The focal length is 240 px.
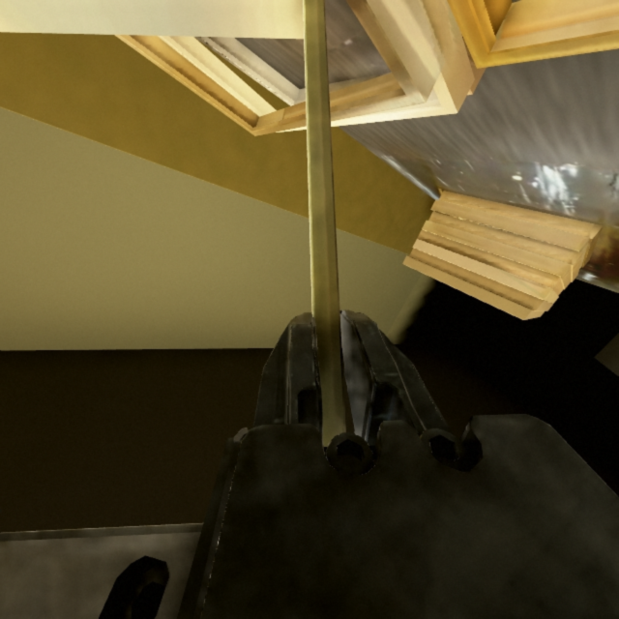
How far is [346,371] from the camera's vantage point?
0.086 meters

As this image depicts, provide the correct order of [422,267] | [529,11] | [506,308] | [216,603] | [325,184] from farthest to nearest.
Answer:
[422,267] → [506,308] → [529,11] → [325,184] → [216,603]

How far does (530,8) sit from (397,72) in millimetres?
66

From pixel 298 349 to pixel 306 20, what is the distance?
6.21 inches

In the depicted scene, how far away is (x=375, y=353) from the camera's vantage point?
0.062 m

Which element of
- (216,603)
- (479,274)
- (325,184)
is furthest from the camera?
(479,274)

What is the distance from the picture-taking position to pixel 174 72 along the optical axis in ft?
1.005

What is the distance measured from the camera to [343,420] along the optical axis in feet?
0.285

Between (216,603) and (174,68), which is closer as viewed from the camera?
(216,603)

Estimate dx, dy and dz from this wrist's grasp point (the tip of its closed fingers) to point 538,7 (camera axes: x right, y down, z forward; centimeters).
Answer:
(11.1, -15.7, 1.8)

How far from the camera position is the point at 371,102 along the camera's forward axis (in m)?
0.194

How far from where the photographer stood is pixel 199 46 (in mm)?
313

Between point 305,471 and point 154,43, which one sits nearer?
point 305,471

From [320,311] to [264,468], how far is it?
0.071m

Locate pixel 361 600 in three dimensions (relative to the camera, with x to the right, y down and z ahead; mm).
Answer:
(4, 20, 17)

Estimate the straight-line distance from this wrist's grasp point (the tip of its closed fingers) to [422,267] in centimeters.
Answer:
66.1

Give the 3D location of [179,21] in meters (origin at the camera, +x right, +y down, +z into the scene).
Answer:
(-0.074, -0.163, 0.138)

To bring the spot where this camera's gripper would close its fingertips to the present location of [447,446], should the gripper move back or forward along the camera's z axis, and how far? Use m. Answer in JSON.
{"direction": "back", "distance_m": 0.078}

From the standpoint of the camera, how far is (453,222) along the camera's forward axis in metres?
0.627

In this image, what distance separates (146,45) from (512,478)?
473mm

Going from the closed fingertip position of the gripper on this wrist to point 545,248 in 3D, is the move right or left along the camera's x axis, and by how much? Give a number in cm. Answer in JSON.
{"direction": "right", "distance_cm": 48.1}

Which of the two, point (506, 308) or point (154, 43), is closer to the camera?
point (154, 43)

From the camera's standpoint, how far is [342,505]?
0.070ft

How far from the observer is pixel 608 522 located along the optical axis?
2.0 cm

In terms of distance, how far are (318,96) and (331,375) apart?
122 mm

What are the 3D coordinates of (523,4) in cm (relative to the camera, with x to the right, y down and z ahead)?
(11.4, -16.2, 12.9)

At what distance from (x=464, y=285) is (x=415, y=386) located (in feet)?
2.147
